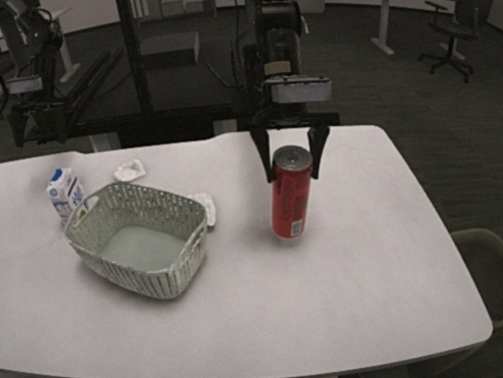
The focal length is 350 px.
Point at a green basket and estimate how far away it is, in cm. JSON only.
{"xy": [131, 260], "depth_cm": 58.4}
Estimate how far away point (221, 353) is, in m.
0.449
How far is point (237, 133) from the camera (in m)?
0.845
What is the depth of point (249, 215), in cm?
63.7
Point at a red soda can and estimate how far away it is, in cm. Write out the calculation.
Pixel: (291, 216)
Opposite edges: (271, 192), (309, 192)
Size in the image = 309 - 271 = 38 px
Actual size ≈ 5.4 cm
Depth = focal length · actual size / size in the image = 350 · 5.4 / 38 = 49.7 cm
